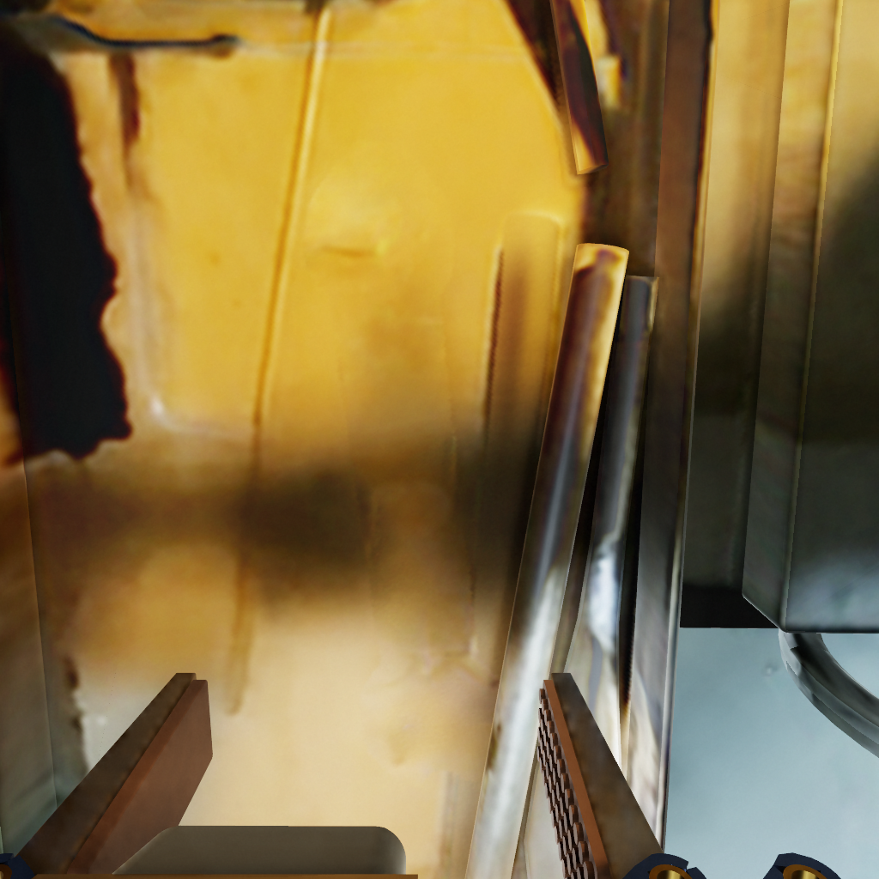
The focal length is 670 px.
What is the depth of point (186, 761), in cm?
13.9
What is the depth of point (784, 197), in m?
0.203
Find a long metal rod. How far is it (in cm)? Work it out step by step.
Position in the image: (527, 657)
Endpoints: (521, 559), (569, 567)
Span in the image = sqrt((569 - 521)**2 + (567 - 559)**2) = 49 px
Physical span ~ 1.3 cm
Depth = focal length * physical span / span in the image = 670 * 1.3 / 49 = 17.8 cm
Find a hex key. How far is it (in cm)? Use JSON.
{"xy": [585, 107], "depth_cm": 16.1}
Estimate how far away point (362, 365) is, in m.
0.180
